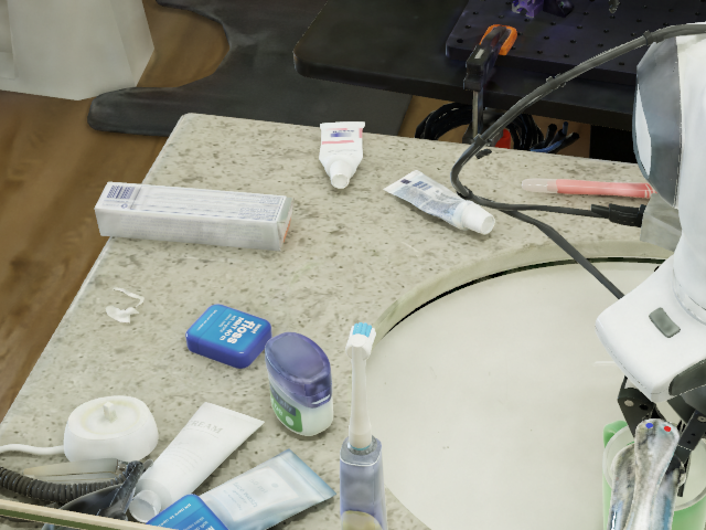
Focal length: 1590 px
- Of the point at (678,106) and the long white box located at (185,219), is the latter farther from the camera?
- Yes.
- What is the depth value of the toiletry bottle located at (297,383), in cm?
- I'd estimate 102.2 centimeters.
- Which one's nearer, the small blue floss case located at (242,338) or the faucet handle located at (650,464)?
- The faucet handle.
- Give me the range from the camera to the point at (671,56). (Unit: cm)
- Close to 91.9 centimeters.
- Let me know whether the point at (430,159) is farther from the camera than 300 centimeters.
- No.
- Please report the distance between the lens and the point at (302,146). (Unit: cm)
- Close to 131.3 centimeters.
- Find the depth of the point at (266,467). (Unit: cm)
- It's 102.7 centimeters away.
